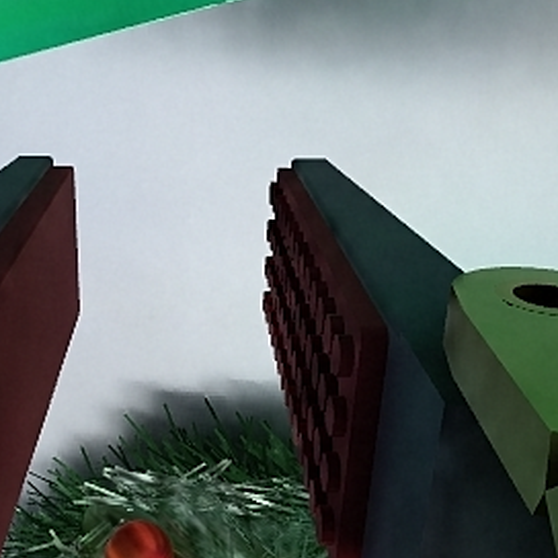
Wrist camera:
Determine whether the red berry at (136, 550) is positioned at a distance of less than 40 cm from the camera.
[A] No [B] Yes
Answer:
[B]
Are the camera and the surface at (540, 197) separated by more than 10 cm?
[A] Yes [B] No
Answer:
[A]
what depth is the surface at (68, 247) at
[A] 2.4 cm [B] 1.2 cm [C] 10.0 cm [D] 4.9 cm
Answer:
[C]
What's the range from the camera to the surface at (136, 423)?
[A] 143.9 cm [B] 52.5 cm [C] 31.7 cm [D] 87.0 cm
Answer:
[C]
